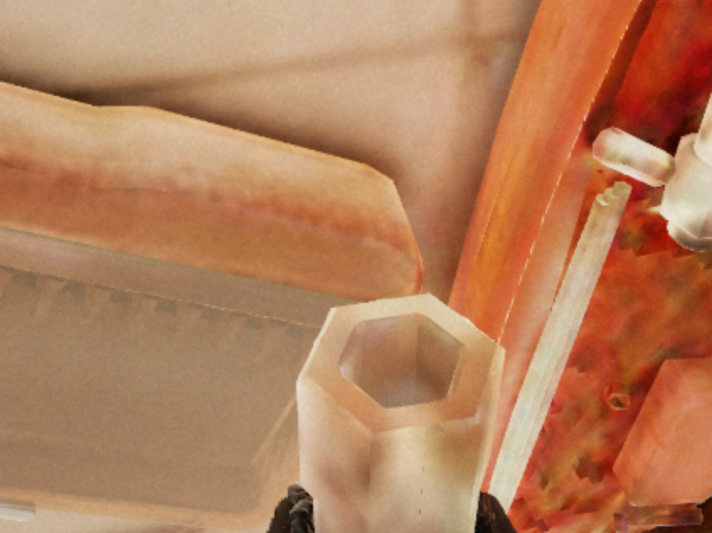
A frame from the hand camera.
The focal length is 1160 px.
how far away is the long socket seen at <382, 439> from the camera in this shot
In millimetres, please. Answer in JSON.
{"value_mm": 91}
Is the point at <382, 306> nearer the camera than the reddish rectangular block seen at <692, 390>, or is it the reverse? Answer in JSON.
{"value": "point at <382, 306>"}
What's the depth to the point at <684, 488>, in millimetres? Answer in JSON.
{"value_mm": 283}
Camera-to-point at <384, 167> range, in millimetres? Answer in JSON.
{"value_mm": 247}
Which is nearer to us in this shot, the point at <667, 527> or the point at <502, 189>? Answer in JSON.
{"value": "point at <502, 189>"}
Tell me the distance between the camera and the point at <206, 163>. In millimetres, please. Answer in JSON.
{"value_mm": 213}
